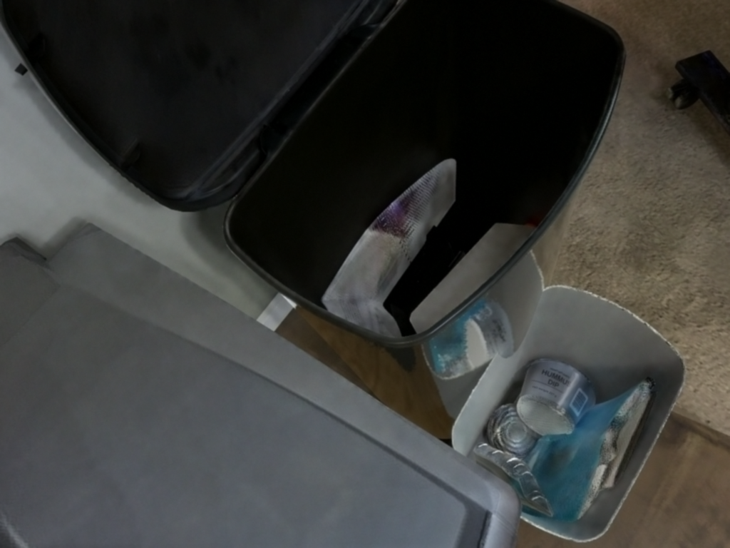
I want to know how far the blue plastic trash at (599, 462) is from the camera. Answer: Close to 788 millimetres.
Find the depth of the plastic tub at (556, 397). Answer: Maybe 914 millimetres.
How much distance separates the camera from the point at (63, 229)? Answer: Its depth is about 679 millimetres.
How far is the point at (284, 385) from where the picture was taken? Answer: Roughly 463 millimetres.
